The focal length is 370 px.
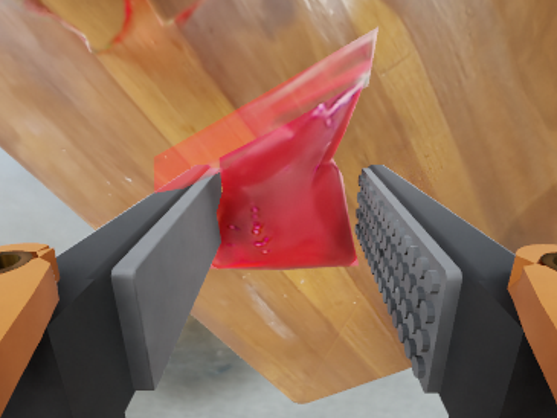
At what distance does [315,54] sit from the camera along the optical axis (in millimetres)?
220

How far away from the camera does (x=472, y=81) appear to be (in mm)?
223

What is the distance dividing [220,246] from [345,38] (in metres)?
0.160

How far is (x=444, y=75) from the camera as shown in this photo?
0.223 metres

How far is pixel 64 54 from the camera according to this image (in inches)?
8.92

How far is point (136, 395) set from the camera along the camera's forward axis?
1.486 meters

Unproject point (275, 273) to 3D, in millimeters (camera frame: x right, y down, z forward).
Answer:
(-1, 56, 305)

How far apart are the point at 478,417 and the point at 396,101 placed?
0.706ft

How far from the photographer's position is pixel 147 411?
1542 millimetres

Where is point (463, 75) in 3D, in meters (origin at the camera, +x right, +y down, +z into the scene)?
(0.108, -0.076, 0.222)

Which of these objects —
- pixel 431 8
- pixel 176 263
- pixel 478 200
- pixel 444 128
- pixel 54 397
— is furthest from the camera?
pixel 478 200

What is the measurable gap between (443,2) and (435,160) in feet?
0.299

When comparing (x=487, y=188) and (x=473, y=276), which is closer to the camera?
(x=473, y=276)

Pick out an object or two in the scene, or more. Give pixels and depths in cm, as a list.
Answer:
- red sachet [261,214]: 9.8 cm

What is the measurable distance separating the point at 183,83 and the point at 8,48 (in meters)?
0.100

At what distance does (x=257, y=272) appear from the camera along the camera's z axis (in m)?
0.305

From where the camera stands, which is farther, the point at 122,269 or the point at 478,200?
the point at 478,200

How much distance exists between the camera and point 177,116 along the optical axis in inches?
9.53
